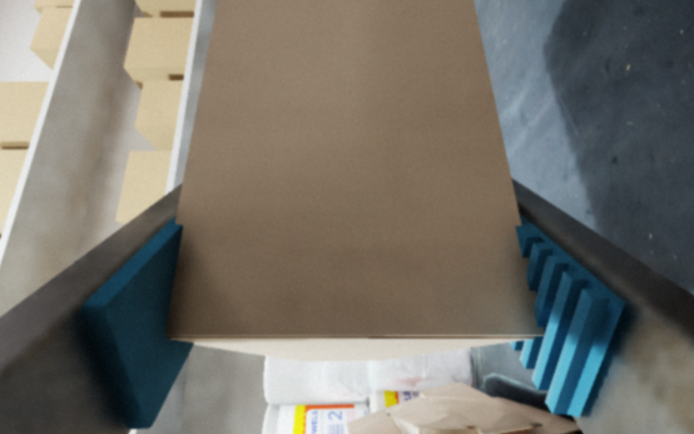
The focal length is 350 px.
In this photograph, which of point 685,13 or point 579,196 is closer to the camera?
point 685,13

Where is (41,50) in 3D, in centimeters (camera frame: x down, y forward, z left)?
(-54.5, 114.3, 100.3)

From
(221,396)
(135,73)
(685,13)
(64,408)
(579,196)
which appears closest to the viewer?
(64,408)

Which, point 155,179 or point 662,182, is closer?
point 662,182

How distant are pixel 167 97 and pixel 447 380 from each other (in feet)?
3.712

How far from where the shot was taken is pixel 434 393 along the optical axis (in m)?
0.516

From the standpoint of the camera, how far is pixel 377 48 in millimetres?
76

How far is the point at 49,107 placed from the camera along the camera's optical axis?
1.016 meters

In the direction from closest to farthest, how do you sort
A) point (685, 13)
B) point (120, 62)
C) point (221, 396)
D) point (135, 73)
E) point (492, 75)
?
point (685, 13), point (492, 75), point (221, 396), point (135, 73), point (120, 62)

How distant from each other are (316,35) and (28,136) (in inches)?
55.14

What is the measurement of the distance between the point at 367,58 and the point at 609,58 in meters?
0.349

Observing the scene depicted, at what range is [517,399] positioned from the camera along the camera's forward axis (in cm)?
47.6

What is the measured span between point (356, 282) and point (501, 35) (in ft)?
1.909

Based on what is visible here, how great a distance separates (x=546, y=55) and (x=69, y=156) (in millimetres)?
1293

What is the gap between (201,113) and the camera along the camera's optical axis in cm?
6.9

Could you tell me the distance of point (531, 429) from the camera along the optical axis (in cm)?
36.4

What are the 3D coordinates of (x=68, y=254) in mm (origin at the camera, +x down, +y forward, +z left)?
(115, 1075, 868)

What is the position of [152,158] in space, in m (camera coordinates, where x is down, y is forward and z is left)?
(-0.169, 1.012, 0.566)

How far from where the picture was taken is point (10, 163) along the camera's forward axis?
98.1 cm

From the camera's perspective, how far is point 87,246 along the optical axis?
3.669 ft

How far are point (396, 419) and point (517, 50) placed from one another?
0.503 m

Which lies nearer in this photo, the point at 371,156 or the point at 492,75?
the point at 371,156

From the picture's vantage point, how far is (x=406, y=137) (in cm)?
6.7
